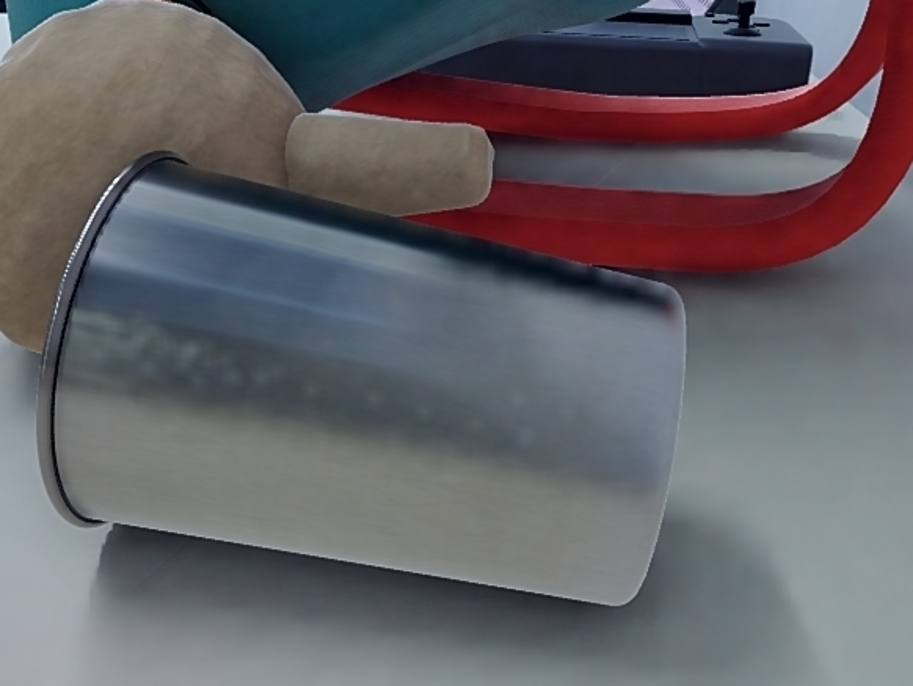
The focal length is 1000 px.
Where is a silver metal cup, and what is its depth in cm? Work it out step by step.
Pixel: (242, 372)
Endpoints: (47, 328), (678, 420)
Span in the image = √((678 - 47)² + (420 - 328)²) = 638 px
True span ≈ 8.3 cm
Distance from the camera = focal length · true span / span in the image = 1000 · 8.3 / 638 = 13.0 cm
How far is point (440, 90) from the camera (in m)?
0.412
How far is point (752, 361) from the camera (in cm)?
22.6
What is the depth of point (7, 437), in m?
0.190
